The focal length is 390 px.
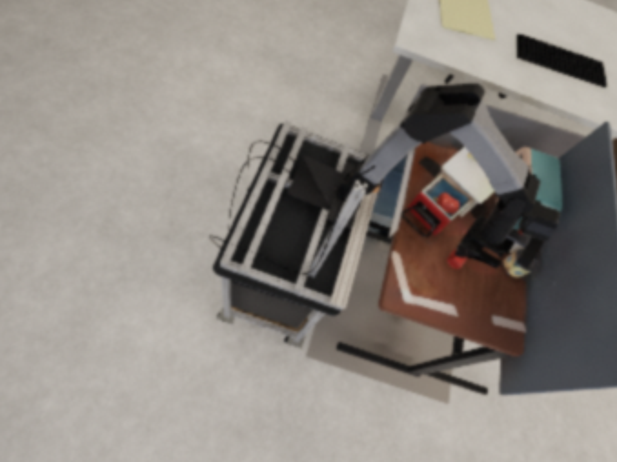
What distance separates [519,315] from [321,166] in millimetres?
677

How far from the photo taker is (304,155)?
116.0 cm

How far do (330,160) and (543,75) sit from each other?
35.07 inches

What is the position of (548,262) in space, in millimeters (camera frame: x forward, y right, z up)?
(1030, 647, -85)

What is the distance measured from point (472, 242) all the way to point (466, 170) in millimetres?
268

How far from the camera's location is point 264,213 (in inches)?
39.82

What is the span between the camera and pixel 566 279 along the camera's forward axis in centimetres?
94.3

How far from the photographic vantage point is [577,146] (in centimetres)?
107.8

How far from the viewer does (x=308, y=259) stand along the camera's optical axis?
98.6 cm

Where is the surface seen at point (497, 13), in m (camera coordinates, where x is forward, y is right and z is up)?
(1.503, 0.742, 0.852)

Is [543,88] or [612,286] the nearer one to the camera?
[612,286]

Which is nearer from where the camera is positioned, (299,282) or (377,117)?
(299,282)

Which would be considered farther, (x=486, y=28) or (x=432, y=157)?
(x=486, y=28)

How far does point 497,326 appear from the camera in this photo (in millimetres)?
1008

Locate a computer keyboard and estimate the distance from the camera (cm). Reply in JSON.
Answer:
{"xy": [566, 66], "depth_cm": 140.7}

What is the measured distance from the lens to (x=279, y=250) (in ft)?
3.34

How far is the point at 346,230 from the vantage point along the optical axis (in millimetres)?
1078

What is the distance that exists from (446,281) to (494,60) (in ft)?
2.84
